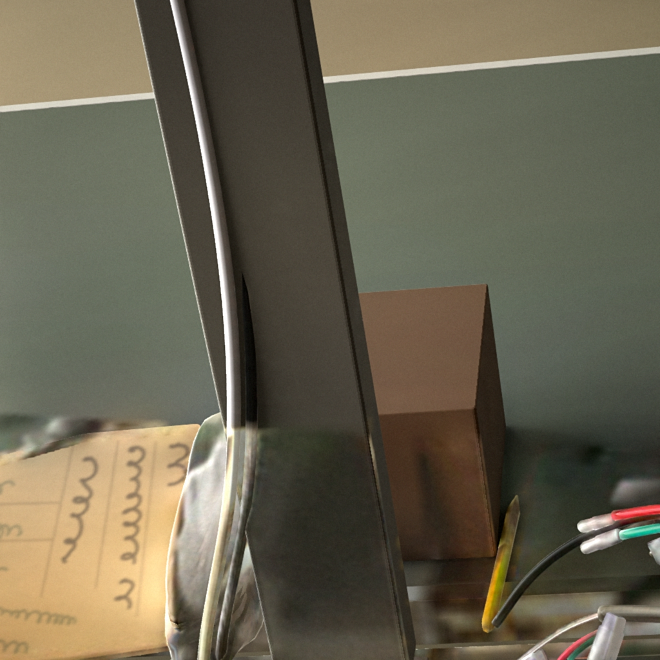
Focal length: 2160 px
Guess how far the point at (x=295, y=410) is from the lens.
97.0cm
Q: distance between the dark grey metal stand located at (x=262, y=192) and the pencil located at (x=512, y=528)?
27.5cm
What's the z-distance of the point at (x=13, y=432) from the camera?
126.6cm
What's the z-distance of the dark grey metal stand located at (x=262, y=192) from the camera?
91.4cm
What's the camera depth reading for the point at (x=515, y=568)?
108.5cm
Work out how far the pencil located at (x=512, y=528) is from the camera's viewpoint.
110.2cm
